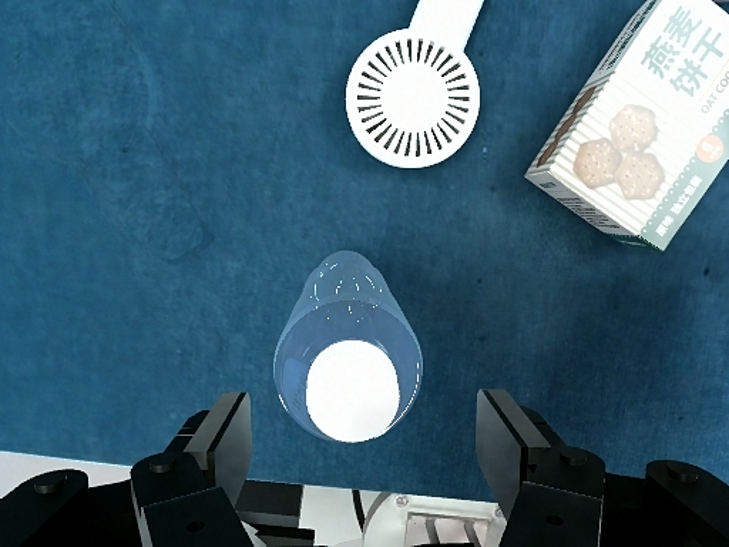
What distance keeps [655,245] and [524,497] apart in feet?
1.094

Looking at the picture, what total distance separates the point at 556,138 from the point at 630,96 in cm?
5.2

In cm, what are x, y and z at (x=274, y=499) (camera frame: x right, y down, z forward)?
(-7.7, 19.3, 45.1)

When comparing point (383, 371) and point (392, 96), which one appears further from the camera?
point (392, 96)

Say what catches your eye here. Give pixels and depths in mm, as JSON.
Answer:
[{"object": "white handheld fan", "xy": [412, 76], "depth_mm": 354}]

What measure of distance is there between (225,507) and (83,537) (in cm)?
3.4

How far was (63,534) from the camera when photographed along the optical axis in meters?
0.092

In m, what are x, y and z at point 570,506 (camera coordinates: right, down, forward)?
(0.031, 0.035, 0.080)

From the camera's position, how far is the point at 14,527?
8.3cm

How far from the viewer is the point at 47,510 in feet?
0.288

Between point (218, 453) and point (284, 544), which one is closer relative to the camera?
point (218, 453)

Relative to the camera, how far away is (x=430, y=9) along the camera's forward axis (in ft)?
1.163

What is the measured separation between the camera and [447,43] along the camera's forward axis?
35.5 centimetres

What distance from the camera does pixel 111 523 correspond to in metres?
0.095

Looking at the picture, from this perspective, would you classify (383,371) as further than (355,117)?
No

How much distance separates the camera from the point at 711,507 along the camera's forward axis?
0.289 feet

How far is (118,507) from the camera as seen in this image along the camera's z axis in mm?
97

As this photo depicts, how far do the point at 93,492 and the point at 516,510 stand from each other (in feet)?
0.260
